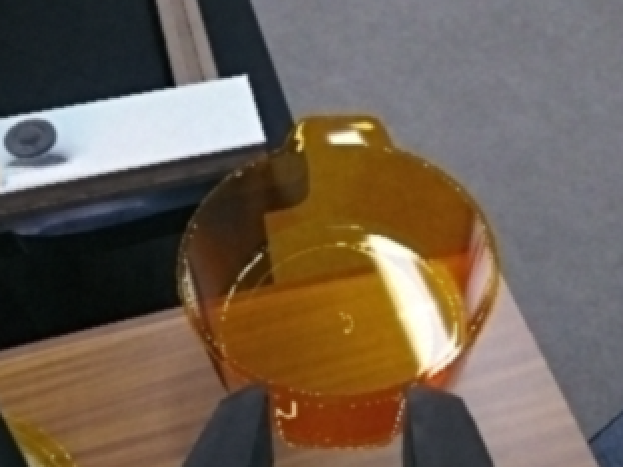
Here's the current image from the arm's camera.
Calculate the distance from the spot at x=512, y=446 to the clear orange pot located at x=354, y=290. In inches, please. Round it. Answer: 3
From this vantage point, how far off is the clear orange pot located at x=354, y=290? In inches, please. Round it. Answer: 9
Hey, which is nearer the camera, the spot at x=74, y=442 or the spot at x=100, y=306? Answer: spot at x=74, y=442
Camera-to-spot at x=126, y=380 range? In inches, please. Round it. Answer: 8
